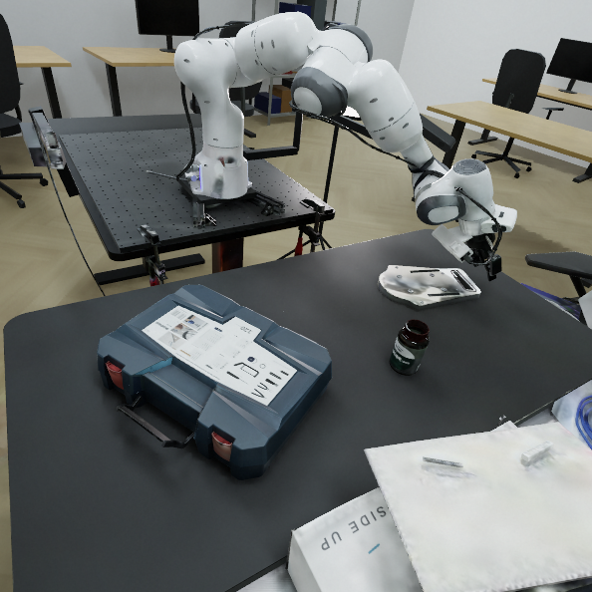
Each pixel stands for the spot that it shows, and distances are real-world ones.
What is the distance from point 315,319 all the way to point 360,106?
0.48m

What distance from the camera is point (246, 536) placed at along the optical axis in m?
0.60

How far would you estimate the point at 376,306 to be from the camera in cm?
106.7

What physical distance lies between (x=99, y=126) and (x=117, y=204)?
0.80 m

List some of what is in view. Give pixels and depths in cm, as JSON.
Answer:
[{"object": "white flat panel", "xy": [545, 493], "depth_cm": 49.7}, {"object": "bottle", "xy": [407, 363], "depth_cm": 85.7}, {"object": "dark blue case", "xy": [199, 351], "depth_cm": 75.5}, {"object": "silver plate", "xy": [424, 280], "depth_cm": 114.8}]

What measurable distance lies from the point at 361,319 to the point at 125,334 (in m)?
0.54

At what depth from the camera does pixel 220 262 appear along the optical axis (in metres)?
1.26

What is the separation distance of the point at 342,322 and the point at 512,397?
1.303 ft

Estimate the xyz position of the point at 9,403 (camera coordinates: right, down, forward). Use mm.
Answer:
(-504, 189, 729)

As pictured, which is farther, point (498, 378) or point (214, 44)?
point (214, 44)

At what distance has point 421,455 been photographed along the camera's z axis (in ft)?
1.86

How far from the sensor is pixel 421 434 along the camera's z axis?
0.77 meters

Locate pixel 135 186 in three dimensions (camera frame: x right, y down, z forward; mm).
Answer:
(-496, -336, 1275)

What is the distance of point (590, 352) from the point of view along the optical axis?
101.1 centimetres

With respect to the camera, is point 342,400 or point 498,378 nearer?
point 342,400

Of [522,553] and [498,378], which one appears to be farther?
[498,378]

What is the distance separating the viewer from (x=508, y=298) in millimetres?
1162

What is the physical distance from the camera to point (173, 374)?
0.72 metres
